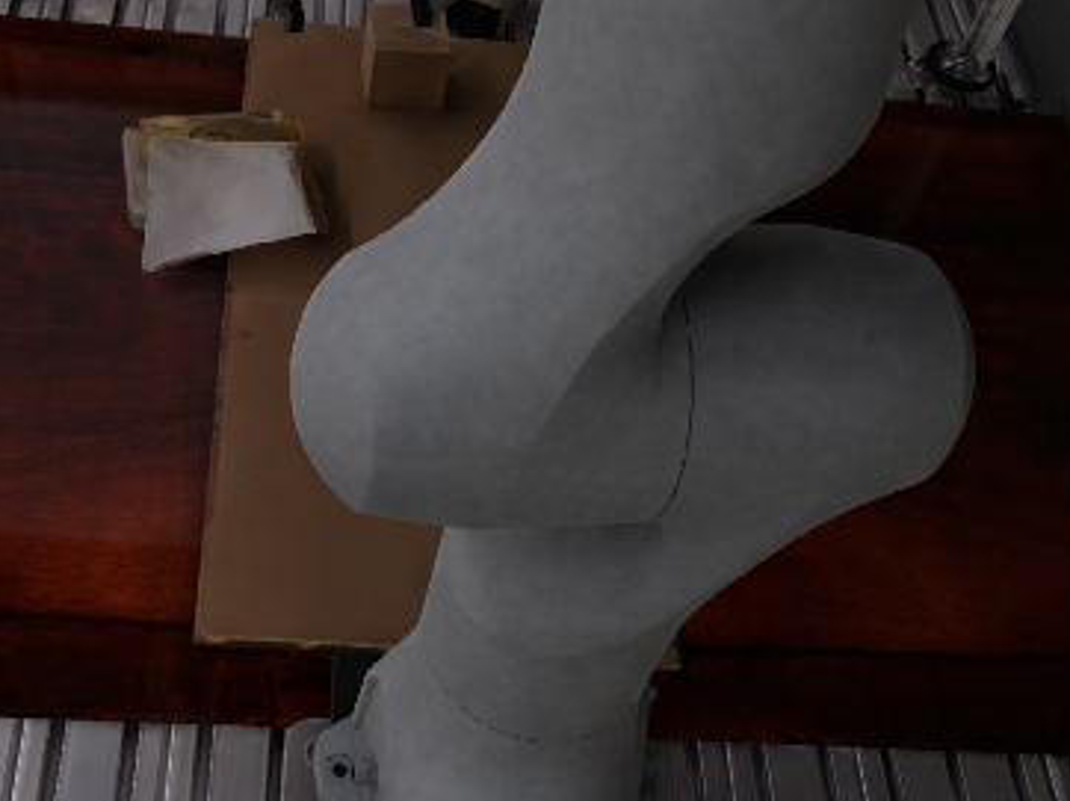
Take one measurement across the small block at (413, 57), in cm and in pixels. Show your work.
True span ≈ 6.7 cm
Edge pixels: (364, 57), (452, 57)
Span in pixels = 452 - 364 = 88 px
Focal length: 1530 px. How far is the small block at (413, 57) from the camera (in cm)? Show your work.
Depth = focal length · true span / span in pixels = 1530 · 6.7 / 88 = 116.5 cm
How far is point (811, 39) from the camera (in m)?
0.429
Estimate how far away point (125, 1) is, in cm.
125.9
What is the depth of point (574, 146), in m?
0.467
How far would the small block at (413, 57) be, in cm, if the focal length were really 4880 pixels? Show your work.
Depth = focal length · true span / span in pixels = 4880 · 6.7 / 88 = 371.5 cm
